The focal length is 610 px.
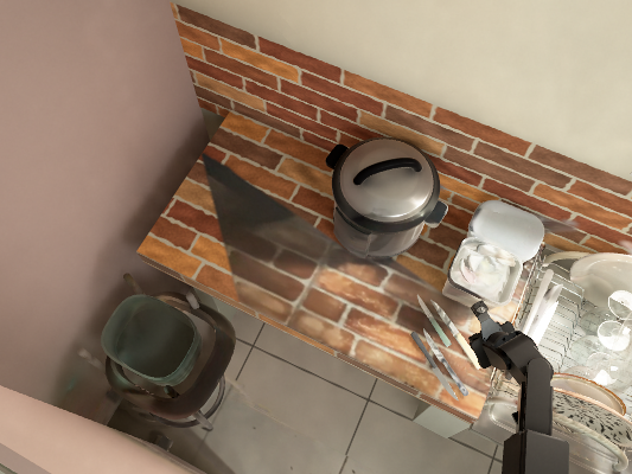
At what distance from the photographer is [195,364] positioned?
1.835 metres

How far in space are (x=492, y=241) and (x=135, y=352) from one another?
3.477ft

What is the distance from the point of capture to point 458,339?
59.36 inches

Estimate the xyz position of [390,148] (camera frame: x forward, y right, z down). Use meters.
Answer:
(1.458, 0.179, -0.212)

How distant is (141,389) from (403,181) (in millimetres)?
967

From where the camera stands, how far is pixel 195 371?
71.92 inches

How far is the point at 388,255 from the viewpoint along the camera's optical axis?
157.9 centimetres

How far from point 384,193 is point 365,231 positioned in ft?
0.348

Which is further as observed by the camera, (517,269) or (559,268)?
(559,268)

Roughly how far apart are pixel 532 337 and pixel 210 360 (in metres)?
0.896

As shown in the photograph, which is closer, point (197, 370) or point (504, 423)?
point (504, 423)

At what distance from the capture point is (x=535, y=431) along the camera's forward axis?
1.079 metres

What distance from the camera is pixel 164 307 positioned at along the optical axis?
1.762 metres

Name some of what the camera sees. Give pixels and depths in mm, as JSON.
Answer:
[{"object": "plastic storage tub", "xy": [514, 277], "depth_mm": 1451}, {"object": "wire dish rack", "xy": [585, 430], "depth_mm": 1318}, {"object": "cooking pot", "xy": [407, 189], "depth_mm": 1412}]

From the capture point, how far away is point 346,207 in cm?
143.0

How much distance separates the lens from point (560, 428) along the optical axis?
4.880ft

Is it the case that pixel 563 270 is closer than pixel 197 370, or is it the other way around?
pixel 563 270

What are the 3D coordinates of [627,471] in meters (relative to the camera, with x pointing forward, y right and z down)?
(1.449, 0.735, 0.552)
